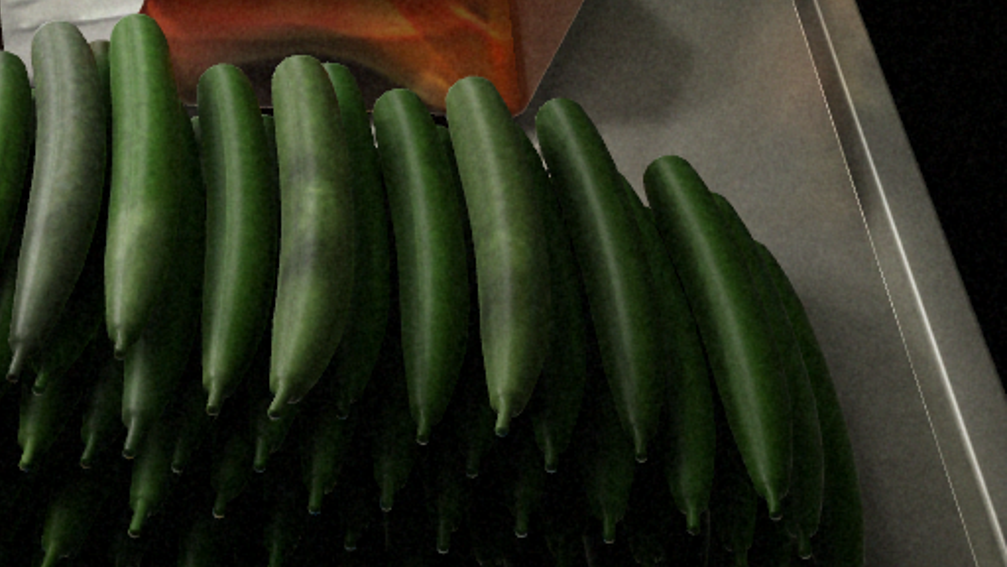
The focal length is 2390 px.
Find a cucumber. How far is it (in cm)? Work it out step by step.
Position in the image: (602, 237)
Opposite edges: (584, 284), (650, 265)
Size in pixels = sqrt((650 - 584)**2 + (284 - 265)**2) = 69 px
Physical size ~ 2.9 cm
Distance = focal length * physical size / size in pixels = 2390 * 2.9 / 69 = 100.4 cm
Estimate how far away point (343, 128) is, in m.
1.06
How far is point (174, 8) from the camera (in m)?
1.40
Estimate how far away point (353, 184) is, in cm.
105.6
